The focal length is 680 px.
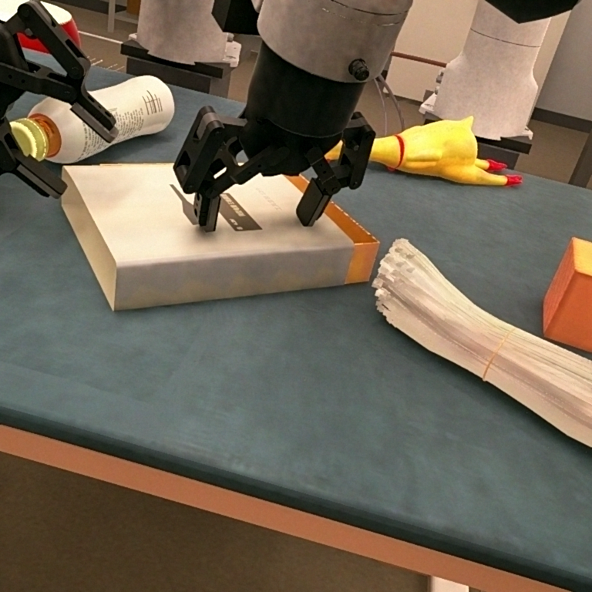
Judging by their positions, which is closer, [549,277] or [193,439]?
[193,439]

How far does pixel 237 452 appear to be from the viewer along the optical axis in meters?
0.396

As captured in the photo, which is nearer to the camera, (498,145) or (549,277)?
(549,277)

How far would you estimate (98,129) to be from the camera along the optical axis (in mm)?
510

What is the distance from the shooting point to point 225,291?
0.528 metres

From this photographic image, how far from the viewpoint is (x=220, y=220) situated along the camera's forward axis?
21.82 inches

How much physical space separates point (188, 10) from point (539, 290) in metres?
0.712

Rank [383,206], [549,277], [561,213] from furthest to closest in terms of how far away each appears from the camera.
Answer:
[561,213]
[383,206]
[549,277]

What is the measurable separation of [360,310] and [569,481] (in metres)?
0.205

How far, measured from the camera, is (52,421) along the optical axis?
1.281ft

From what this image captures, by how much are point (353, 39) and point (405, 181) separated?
45.4cm

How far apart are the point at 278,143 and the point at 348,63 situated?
0.285ft

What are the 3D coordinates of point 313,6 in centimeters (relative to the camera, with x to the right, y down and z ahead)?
(1.0, -16.6, 39.1)

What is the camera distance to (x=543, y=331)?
58.6 cm

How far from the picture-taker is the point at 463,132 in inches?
33.54

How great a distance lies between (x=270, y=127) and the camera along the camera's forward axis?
1.547 ft

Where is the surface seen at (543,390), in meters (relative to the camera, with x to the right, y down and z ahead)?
(0.167, 0.064, 0.458)
